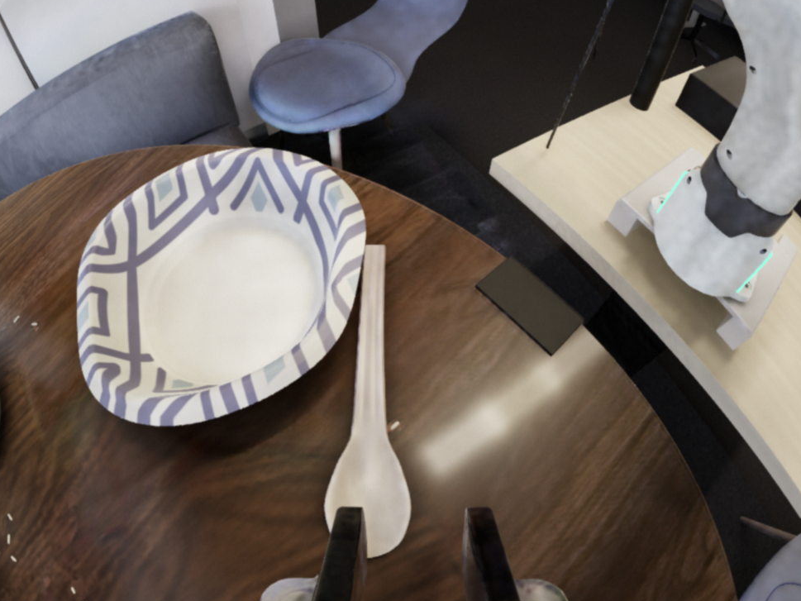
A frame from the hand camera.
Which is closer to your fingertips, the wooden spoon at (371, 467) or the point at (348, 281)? the wooden spoon at (371, 467)
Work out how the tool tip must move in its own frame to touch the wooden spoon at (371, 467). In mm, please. left by 16 mm; down by 14 mm; forward by 60 mm
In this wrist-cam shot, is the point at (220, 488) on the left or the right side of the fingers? left
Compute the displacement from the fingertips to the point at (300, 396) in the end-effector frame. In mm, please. left by 49 mm; up by 9 mm; forward by 81 mm
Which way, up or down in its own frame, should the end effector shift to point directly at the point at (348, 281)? up
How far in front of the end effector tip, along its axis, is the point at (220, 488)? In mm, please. about 54 mm
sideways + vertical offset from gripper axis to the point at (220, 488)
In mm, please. left by 82 mm; down by 26 mm
